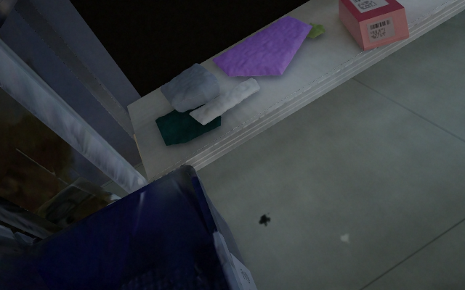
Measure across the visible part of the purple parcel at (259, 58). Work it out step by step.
Actual span: about 29.2 cm
Edge pixels: (230, 76), (312, 27)
Span in pixels = sqrt((312 - 230)^2 + (76 - 27)^2) = 96 px
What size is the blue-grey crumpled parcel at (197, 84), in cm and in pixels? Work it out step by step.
Actual span: about 14.4 cm
Edge pixels: (170, 104), (213, 74)
Span in pixels = sqrt((213 - 170)^2 + (104 - 74)^2) = 52 px
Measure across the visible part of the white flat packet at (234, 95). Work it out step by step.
Actual span: about 19.7 cm
Edge pixels: (195, 119), (257, 83)
Span in pixels = sqrt((257 - 195)^2 + (119 - 83)^2) = 72 px
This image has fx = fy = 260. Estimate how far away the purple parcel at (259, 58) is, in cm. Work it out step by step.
Depth = focal length * actual span / span in pixels = 260 * 29.2 / 96 = 79.1 cm
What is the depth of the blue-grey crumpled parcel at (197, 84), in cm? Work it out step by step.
Depth = focal length * actual span / span in pixels = 260 * 14.4 / 52 = 72.0 cm
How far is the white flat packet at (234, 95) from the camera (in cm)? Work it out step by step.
Depth = focal length * actual span / span in pixels = 260 * 19.7 / 72 = 71.1 cm
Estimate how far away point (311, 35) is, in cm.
80.0
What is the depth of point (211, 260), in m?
0.736
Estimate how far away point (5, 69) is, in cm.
37.4
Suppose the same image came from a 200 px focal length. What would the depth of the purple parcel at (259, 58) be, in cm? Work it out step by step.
Depth = focal length * actual span / span in pixels = 200 * 29.2 / 96 = 60.8 cm
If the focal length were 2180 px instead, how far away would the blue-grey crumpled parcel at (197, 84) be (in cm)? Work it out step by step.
Depth = focal length * actual span / span in pixels = 2180 * 14.4 / 52 = 603.7 cm
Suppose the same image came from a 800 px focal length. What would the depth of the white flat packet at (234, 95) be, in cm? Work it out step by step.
Depth = focal length * actual span / span in pixels = 800 * 19.7 / 72 = 218.9 cm
